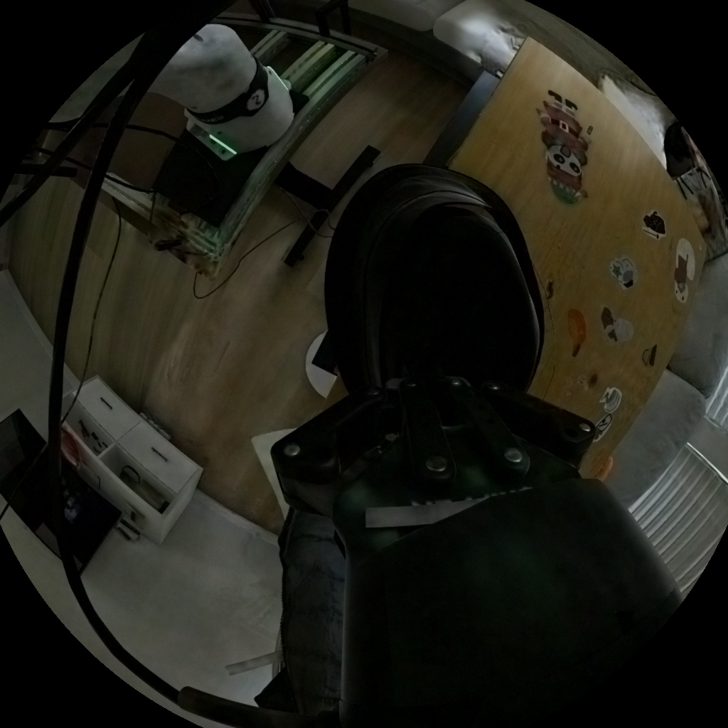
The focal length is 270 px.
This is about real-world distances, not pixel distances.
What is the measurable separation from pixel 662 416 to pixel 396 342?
4.303 feet

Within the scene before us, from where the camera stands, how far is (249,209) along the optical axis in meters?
0.419

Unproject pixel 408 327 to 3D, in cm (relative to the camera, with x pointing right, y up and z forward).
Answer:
(2.6, 2.2, 15.9)

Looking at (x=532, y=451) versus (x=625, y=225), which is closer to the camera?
(x=532, y=451)

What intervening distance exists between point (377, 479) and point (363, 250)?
0.180 meters

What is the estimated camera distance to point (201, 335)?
4.163 feet

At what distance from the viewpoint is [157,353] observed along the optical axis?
4.331 ft

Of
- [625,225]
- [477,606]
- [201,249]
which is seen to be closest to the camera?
[477,606]

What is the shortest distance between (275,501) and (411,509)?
1.959 meters

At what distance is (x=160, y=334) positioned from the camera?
127.6cm

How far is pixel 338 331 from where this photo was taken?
25.5cm

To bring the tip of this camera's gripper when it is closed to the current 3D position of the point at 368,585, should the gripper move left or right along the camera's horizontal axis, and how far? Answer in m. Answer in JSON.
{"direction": "left", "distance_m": 0.032}

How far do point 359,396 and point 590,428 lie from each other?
0.100 metres

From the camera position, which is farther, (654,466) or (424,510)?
(654,466)

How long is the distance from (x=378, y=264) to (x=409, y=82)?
4.592 feet

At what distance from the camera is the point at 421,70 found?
2.449 feet

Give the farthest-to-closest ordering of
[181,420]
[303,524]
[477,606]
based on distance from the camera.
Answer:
1. [181,420]
2. [303,524]
3. [477,606]

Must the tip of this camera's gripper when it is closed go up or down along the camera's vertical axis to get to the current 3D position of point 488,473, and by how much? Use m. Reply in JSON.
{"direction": "down", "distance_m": 0.030}

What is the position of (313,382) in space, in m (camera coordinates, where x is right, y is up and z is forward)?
(-0.246, -0.088, 1.311)

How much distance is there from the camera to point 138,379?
139.6cm

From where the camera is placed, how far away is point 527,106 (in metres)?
0.173

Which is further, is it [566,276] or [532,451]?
[566,276]

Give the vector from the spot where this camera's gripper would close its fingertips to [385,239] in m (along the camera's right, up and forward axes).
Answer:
(-0.018, 0.088, 0.003)

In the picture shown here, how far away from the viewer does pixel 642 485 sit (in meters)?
0.609

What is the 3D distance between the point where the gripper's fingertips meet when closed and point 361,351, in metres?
0.084

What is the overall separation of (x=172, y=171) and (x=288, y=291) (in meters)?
0.842

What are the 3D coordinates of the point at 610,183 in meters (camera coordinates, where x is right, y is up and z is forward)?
(0.317, 0.232, 0.193)
